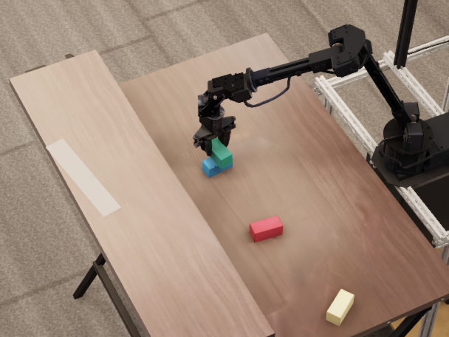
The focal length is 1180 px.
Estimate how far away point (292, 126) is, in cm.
255.7
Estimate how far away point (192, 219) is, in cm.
223.8
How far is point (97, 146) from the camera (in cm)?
236.1
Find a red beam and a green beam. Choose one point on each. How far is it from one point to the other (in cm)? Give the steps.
Red beam: pixel (258, 233), depth ≈ 233.8 cm
Green beam: pixel (218, 157), depth ≈ 241.5 cm
Gap in the image plane ≈ 17.0 cm
Depth gap = 241.5 − 233.8 = 7.7 cm
Straight-line distance = √(gap in the image plane² + depth gap²) = √(17.0² + 7.7²) = 18.7 cm
